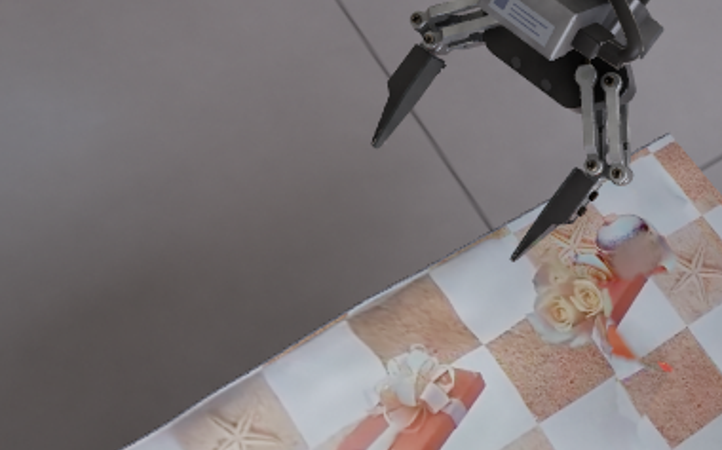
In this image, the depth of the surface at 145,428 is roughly 4.0 feet.
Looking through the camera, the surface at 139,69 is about 4.7 feet away.
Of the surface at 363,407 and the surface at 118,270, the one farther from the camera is the surface at 118,270.
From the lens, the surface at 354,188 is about 4.4 feet away.
